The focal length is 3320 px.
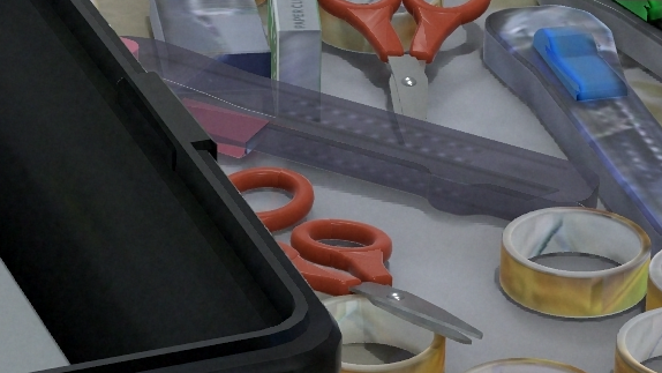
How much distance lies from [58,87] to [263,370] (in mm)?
160

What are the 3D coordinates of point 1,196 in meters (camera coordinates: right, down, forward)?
(-0.080, 0.003, 0.802)

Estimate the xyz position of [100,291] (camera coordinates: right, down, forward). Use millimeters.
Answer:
(-51, 23, 732)

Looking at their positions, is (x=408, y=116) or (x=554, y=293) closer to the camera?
(x=554, y=293)

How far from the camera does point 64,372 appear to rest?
59.1 centimetres

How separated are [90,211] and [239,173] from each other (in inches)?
4.53

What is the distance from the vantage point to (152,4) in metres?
0.925

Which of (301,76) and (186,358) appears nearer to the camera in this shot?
(186,358)

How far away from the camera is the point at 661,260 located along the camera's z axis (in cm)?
79.1

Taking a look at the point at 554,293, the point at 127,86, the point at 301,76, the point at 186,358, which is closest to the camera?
the point at 186,358

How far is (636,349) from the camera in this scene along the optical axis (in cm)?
76.7

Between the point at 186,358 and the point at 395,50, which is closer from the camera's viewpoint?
the point at 186,358

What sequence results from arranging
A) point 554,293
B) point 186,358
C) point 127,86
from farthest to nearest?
point 554,293, point 127,86, point 186,358

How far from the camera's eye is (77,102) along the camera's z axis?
73.0 centimetres

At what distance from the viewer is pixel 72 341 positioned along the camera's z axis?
0.760m

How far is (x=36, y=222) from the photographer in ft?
2.544

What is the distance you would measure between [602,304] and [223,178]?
15.1 cm

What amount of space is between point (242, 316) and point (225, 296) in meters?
0.010

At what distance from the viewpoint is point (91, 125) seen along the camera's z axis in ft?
2.367

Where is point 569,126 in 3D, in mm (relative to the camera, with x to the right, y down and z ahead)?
(62, -16, 863)

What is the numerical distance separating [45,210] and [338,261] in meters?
0.074

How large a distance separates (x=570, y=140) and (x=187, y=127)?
0.202m

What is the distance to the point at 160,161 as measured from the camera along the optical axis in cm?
68.3
